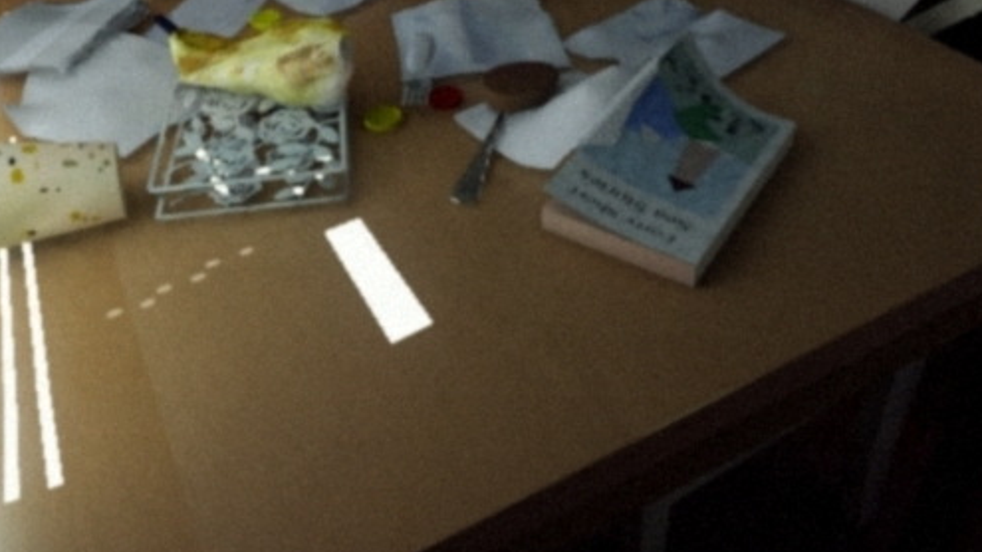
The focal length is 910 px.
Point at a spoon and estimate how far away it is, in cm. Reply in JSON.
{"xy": [473, 179], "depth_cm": 74.3}
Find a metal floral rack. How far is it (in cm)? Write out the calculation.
Pixel: (183, 96)
Endpoints: (156, 150), (349, 150)
Span in the image = 349 − 156 = 193 px
Actual span ≈ 15.9 cm
Depth = focal length × actual span / span in the image = 910 × 15.9 / 193 = 75.0 cm
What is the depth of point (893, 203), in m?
0.69
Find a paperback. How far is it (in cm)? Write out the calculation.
Pixel: (677, 153)
Endpoints: (620, 133), (732, 230)
Span in the image = √((732 − 620)² + (230 − 133)²) = 148 px
Actual span ≈ 11.4 cm
Depth = focal length × actual span / span in the image = 910 × 11.4 / 148 = 70.1 cm
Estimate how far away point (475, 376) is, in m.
0.59
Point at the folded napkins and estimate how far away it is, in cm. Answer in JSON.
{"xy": [62, 22], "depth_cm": 98.0}
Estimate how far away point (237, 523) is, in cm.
51.3
